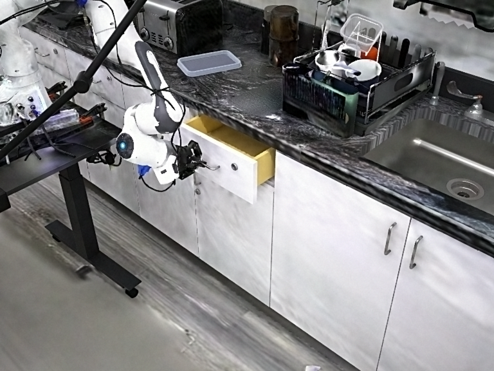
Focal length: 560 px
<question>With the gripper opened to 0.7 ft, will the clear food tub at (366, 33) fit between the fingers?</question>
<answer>Yes</answer>
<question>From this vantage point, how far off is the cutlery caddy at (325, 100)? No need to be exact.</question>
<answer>About 5 ft</answer>
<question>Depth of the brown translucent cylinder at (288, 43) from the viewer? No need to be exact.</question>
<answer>About 7 ft</answer>
